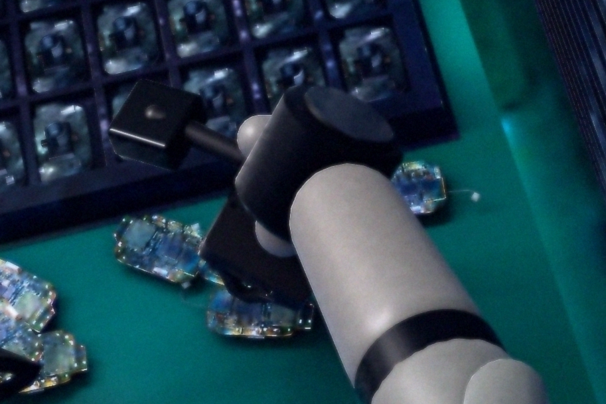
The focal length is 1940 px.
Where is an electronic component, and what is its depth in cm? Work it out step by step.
Pixel: (66, 149)
Edges: (34, 143), (88, 135)
Size in the image = sqrt((88 - 34)**2 + (143 - 135)**2) = 55 px
Physical size ~ 3.6 cm
Depth = focal length * physical size / size in the image = 1940 * 3.6 / 55 = 127.0 cm
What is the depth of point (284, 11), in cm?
131.3
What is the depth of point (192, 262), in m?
1.219
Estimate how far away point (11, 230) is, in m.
1.260
